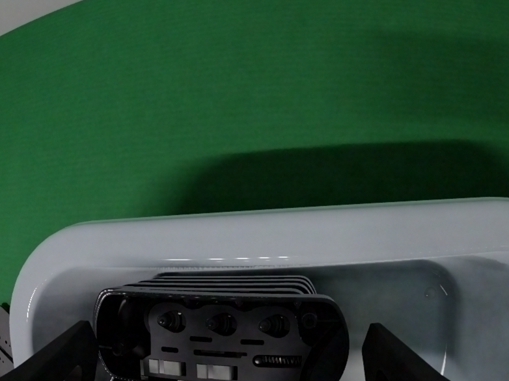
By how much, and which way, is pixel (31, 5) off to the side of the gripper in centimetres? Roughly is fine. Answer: left by 16
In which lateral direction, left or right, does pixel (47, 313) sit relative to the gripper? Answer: left
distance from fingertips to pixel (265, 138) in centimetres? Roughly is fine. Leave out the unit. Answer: 11
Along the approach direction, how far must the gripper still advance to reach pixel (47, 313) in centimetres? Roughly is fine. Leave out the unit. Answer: 1
